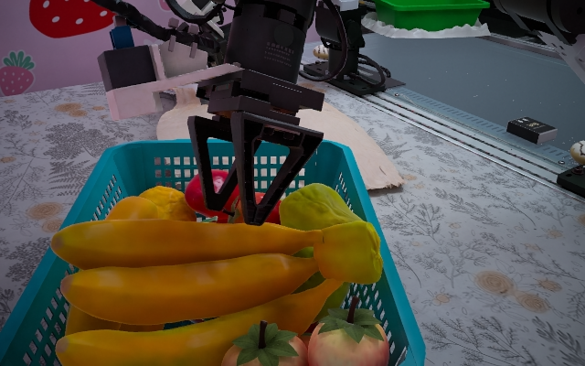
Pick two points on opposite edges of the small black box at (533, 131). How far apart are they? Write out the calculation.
Physical span: about 7.5 cm
Endpoints: (508, 121), (553, 139)
Span in the image = sqrt((553 - 508)^2 + (139 - 121)^2) = 48 px
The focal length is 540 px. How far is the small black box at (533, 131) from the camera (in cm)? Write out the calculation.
Distance from the camera = focal length * physical span / span in the image = 540 * 7.5 / 48 = 84.4 cm
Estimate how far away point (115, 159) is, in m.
0.568
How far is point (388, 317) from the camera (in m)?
0.371
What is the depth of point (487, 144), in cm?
88.0
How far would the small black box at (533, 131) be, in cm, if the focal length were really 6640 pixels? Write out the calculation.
Distance from the camera = focal length * physical span / span in the image = 6640 * 7.5 / 48 = 1037.5 cm
